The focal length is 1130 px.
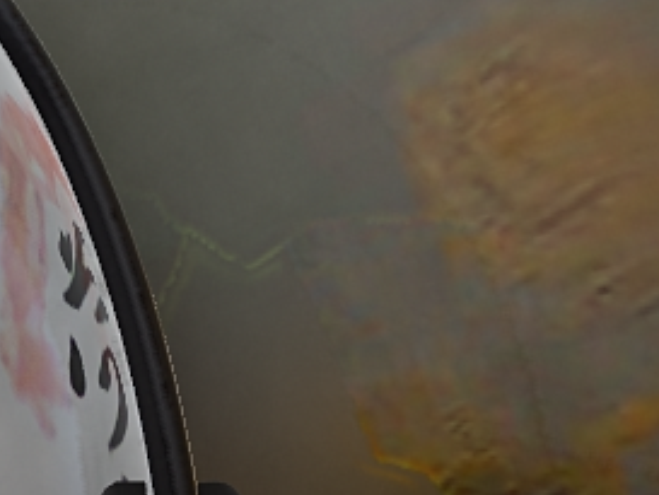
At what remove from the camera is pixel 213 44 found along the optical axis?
0.139m

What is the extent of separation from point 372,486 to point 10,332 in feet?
0.143

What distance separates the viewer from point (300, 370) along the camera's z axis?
0.130 metres

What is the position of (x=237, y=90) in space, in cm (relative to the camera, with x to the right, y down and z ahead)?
(-1.1, -1.9, 13.6)

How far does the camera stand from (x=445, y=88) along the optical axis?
12.5 cm

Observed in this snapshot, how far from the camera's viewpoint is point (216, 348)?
135 mm

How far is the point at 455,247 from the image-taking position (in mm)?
123

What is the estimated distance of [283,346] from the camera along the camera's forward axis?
0.430 ft

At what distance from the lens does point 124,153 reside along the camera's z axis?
14.3 centimetres

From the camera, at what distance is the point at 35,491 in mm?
123

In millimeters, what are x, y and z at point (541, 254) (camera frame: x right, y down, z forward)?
(21, 1, 119)

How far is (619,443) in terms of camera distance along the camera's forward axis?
115 mm

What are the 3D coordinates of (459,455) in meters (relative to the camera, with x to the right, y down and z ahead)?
(0.013, 0.021, 0.121)
